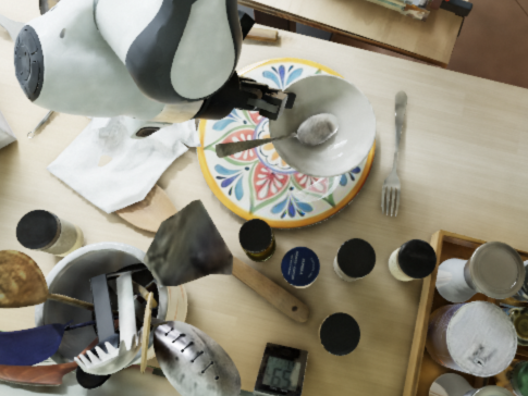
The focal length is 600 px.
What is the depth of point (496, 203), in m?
0.92
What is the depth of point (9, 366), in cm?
56.5
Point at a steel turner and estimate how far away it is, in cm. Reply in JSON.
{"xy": [189, 247], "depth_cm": 63.6}
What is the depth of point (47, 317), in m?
0.67
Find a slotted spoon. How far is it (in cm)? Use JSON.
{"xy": [219, 380], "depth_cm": 58.6}
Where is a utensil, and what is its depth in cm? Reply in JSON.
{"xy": [264, 285], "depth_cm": 84.7}
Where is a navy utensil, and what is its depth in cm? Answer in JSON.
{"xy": [32, 350], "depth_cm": 60.6}
